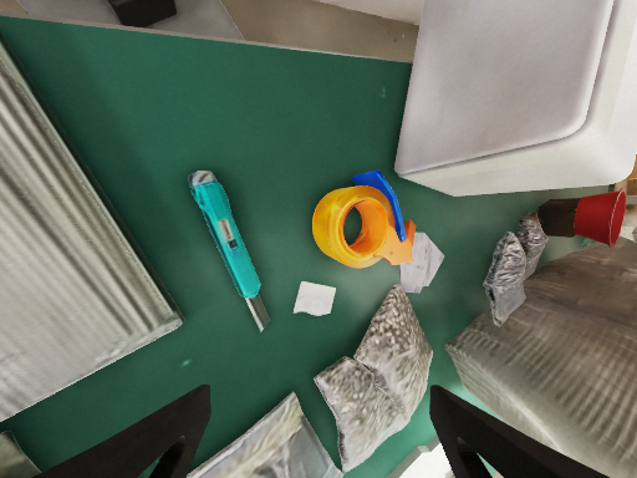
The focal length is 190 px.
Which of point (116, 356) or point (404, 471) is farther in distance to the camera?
point (404, 471)

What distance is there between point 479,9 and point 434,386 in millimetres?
377

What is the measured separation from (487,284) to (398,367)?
0.356m

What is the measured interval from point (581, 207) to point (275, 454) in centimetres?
89.0

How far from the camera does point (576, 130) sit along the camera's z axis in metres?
0.150

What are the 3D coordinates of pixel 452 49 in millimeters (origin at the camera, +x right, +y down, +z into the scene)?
(170, -241, 241)

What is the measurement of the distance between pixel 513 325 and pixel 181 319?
0.639 metres

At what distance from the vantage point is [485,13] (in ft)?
0.690

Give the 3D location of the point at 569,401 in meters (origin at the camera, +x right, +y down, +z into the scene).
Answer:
(0.438, 0.283, 0.331)

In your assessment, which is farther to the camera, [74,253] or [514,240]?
[514,240]

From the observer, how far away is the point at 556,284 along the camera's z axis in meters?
0.530

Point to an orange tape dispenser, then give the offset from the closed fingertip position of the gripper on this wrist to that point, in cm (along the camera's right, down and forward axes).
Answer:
[383, 214], offset (8.5, -9.7, 17.2)

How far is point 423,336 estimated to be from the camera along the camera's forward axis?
0.363m

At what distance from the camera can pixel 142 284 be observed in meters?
0.170

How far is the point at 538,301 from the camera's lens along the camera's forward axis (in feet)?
1.550

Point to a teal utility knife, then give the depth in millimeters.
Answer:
(227, 239), 206 millimeters

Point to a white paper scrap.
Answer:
(306, 300)

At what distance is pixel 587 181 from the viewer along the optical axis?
0.715 ft

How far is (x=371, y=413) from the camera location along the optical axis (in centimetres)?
30.3

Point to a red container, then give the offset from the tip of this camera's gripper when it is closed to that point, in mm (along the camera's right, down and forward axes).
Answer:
(592, 215), offset (707, -125, 411)

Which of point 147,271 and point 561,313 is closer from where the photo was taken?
point 147,271
